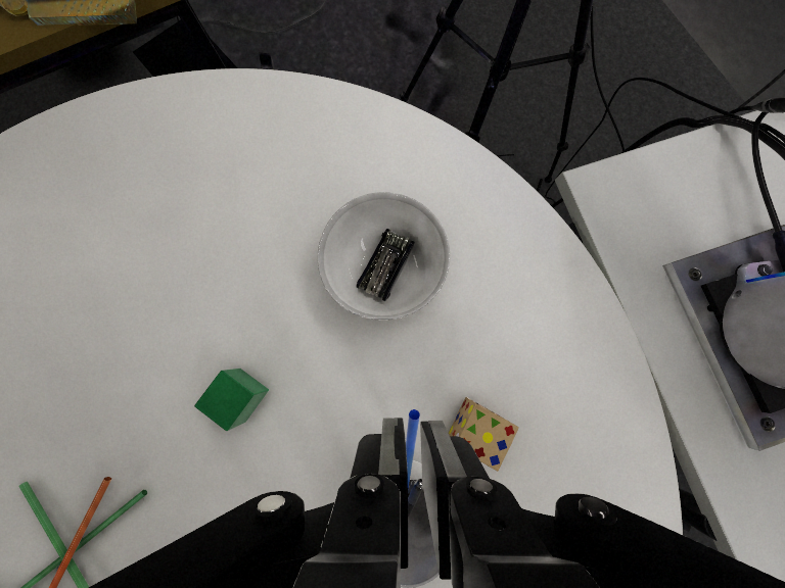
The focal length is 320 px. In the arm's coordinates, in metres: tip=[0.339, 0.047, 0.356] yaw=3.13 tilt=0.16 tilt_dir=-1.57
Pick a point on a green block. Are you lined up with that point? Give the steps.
Green block: at (245, 391)
Going straight down, the gripper lands at: (397, 376)
Error right in the image ≈ -0.177 m
Error up in the image ≈ -0.012 m
Image right, in the arm's axes = (cos(yaw), sin(yaw)) = (cos(3.13), sin(3.13)) = (-1.000, 0.012)
Image up, in the arm's axes = (-sin(yaw), cos(yaw)) = (-0.012, -1.000)
Move = error right · image right + error up · image up = -0.177 · (-1.000, 0.012) + (-0.012) · (-0.012, -1.000) = (0.177, 0.010) m
Goal = tip + move = (0.339, 0.047) + (0.177, 0.010) = (0.516, 0.057) m
Length of the move = √(0.177² + 0.010²) = 0.177 m
Lined up (within 0.02 m)? 0.177 ≥ 0.02, so no
